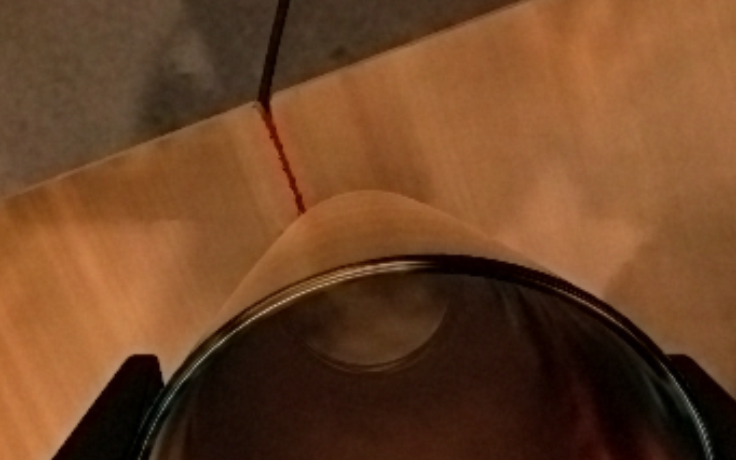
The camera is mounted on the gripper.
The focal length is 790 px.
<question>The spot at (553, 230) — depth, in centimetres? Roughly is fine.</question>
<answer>20 cm, roughly.</answer>
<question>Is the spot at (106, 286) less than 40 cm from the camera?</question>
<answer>Yes</answer>
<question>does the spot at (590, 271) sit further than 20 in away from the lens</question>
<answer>No</answer>
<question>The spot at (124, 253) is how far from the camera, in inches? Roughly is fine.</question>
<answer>Its depth is about 8 in.</answer>
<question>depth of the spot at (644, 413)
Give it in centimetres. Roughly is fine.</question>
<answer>Roughly 11 cm.</answer>
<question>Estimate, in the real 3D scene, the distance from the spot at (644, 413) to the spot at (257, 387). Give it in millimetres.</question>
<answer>80 mm</answer>
